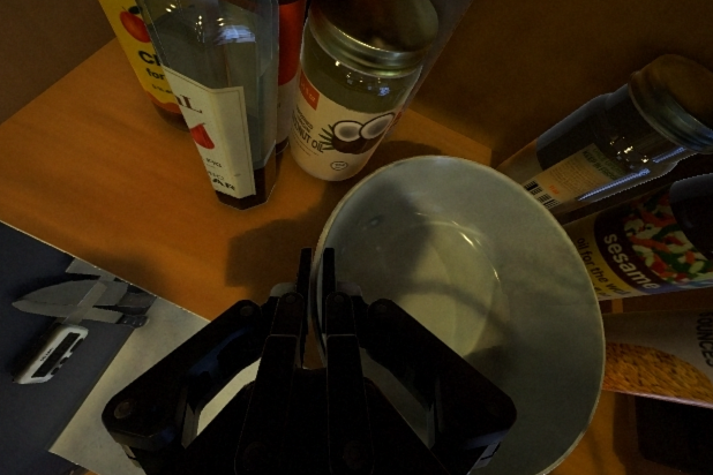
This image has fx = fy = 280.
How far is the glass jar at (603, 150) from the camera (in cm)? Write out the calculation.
True size ~ 6.8 cm
Endpoints: (577, 110), (627, 188)
Size in pixels = sqrt((627 - 577)**2 + (188 - 110)**2) = 93 px
Distance = focal length * true size / size in pixels = 280 * 6.8 / 93 = 20.5 cm
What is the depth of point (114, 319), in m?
0.53
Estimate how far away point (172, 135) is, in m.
0.25
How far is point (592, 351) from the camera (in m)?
0.17
